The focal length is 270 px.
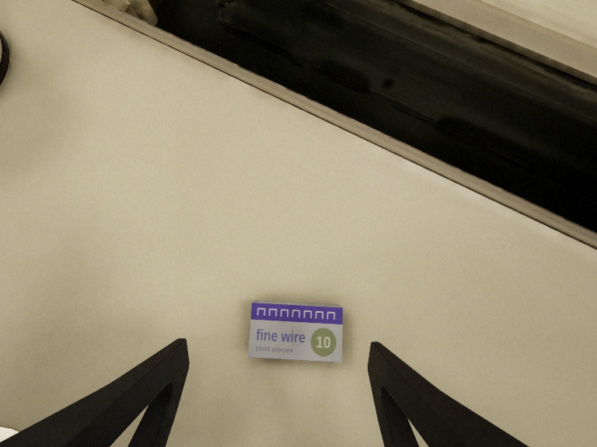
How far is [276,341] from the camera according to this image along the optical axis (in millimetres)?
143

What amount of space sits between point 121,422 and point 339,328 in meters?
0.105

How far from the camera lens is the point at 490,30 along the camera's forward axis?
0.138 metres

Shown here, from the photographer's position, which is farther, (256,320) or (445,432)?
(256,320)

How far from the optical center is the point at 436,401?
66 millimetres

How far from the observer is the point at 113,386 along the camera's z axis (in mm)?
66

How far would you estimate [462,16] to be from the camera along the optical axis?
138 millimetres

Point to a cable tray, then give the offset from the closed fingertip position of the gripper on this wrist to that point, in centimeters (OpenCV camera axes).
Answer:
(452, 8), offset (8.5, -16.0, 3.4)

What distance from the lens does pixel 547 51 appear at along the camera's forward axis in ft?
0.447

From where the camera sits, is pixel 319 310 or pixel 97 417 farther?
pixel 319 310

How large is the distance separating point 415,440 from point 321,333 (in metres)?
0.066

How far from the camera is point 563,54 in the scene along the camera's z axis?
0.135m

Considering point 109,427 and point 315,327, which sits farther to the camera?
point 315,327

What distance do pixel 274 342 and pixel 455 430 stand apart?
0.100 meters

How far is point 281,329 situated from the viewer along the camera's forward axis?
0.472 feet

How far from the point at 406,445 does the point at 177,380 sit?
0.077m

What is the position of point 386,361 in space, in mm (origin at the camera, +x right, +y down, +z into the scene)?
(28, 44, 87)

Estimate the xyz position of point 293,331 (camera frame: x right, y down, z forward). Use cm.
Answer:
(-0.4, 5.8, 14.4)
